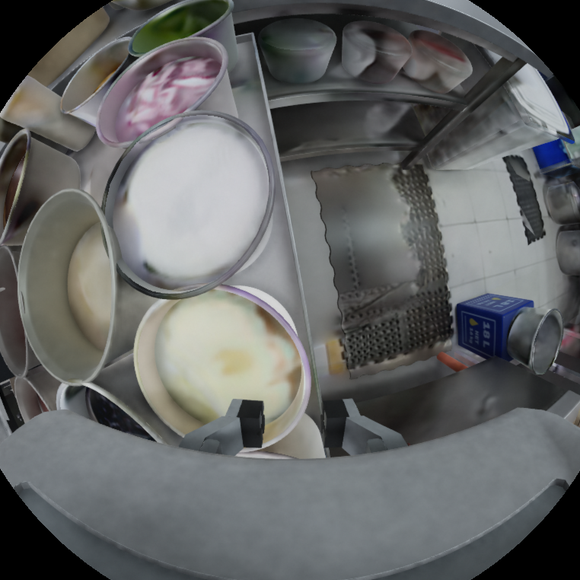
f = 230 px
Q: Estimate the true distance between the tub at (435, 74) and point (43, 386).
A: 90.9 centimeters
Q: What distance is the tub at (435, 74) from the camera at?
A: 31.8 centimeters
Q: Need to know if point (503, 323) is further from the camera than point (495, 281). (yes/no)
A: No
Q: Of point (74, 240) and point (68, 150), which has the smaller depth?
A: Point (74, 240)
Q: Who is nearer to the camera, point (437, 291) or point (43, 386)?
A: Point (43, 386)
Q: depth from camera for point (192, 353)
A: 15.8 centimeters
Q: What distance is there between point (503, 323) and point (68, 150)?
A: 131.6 centimeters
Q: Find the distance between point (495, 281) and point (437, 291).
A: 43.8 centimeters
